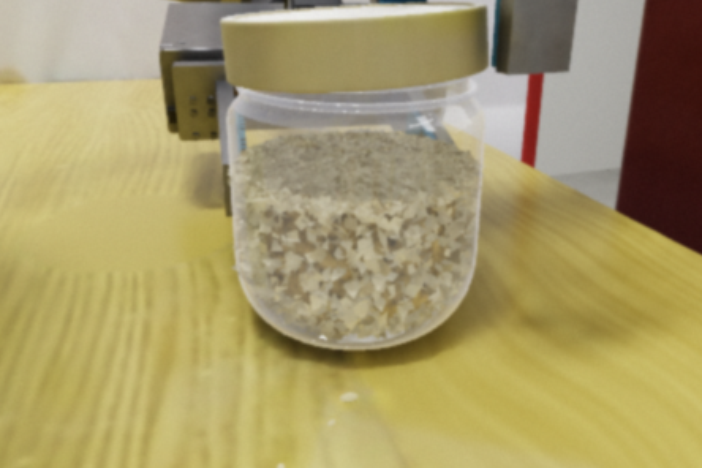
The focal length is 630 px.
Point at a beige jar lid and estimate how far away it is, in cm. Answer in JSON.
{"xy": [394, 56], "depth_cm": 16.3}
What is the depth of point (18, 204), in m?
0.32
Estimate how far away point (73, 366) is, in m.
0.19
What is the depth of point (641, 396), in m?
0.19
